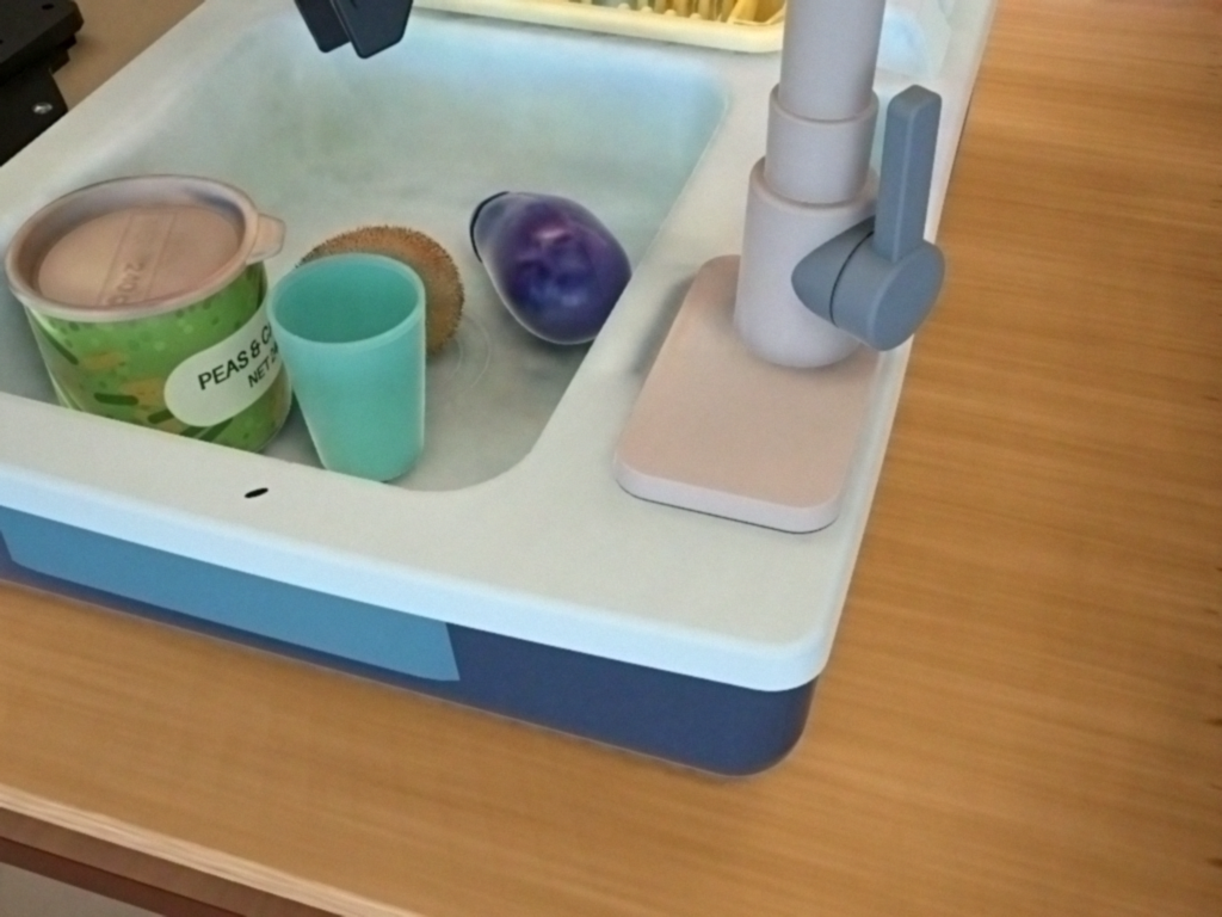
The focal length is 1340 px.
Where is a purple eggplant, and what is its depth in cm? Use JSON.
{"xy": [544, 270], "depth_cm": 38.9}
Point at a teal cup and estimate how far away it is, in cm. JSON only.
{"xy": [351, 389], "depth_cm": 34.2}
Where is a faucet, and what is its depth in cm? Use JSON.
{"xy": [744, 445], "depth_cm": 28.7}
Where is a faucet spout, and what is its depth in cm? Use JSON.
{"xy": [801, 270], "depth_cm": 28.8}
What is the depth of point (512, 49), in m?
0.45
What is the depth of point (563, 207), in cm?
40.4
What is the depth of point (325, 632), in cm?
32.6
